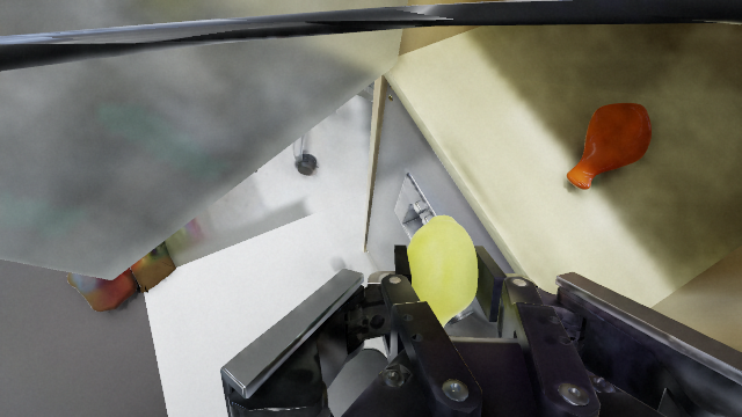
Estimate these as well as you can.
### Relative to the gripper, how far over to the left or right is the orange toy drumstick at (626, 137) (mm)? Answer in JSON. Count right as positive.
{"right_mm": 140}

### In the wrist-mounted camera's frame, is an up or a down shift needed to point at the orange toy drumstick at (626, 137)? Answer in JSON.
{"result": "up"}

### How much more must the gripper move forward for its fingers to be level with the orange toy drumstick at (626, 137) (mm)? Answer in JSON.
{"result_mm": 74}

